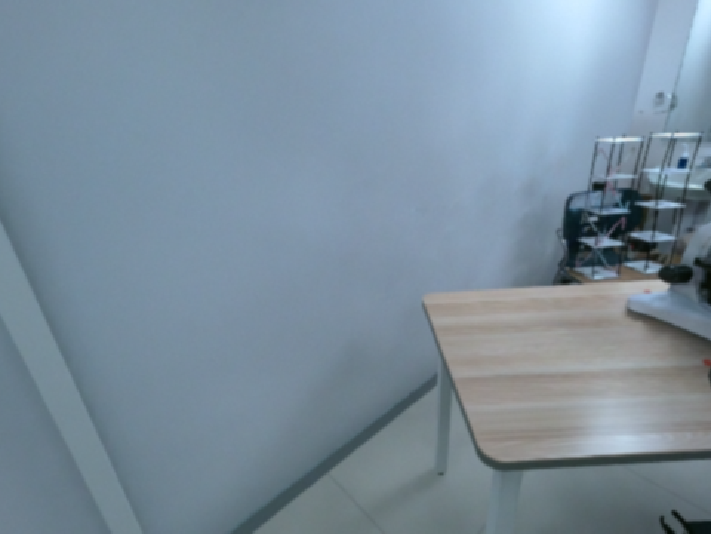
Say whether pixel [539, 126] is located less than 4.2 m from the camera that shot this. yes
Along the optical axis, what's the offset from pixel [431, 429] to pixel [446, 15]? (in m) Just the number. -0.37
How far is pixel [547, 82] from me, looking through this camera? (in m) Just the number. 1.76
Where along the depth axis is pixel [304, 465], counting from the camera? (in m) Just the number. 1.33
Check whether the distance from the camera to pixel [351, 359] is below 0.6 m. no
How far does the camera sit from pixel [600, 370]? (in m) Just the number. 0.80
